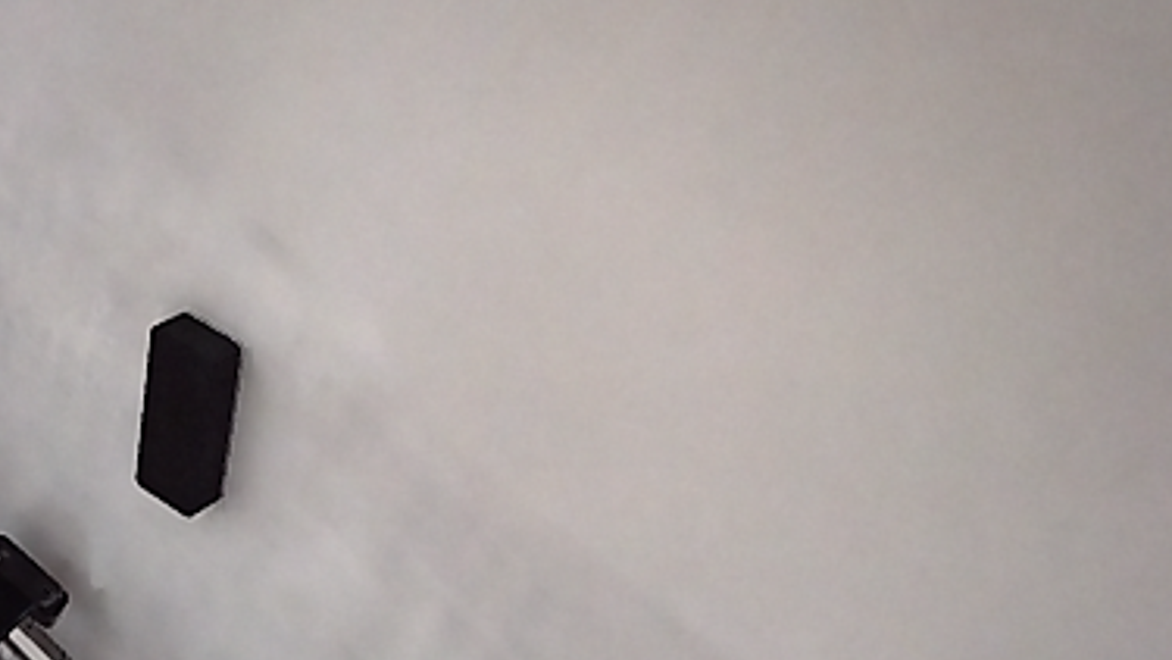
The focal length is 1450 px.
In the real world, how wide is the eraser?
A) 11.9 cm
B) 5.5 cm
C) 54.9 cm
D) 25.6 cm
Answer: B) 5.5 cm
